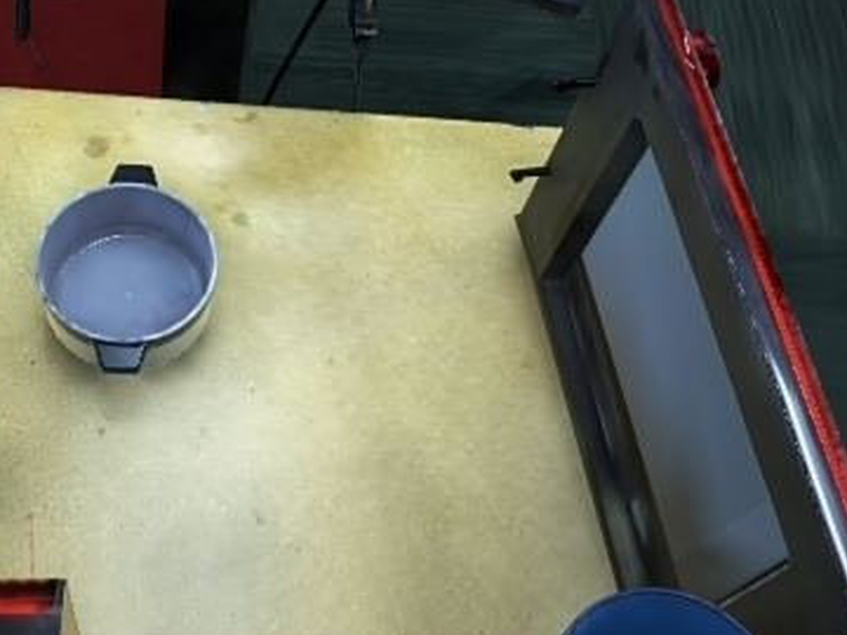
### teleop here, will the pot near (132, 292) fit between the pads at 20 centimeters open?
Yep.

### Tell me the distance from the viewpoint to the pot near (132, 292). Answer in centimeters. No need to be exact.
The pot near (132, 292) sits about 91 centimeters away.

